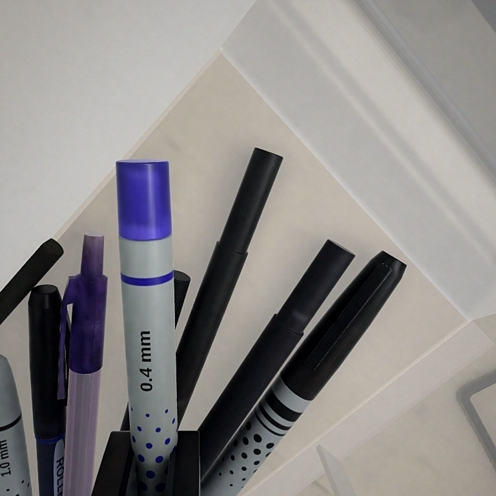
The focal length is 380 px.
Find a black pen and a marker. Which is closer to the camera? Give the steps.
Black pen: at (206, 328), depth ≈ 11.0 cm
Marker: at (155, 234), depth ≈ 6.9 cm
Depths: 6.9 < 11.0
Answer: marker
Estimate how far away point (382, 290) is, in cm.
10.6
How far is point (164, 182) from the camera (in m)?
0.068
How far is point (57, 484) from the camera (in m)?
0.128
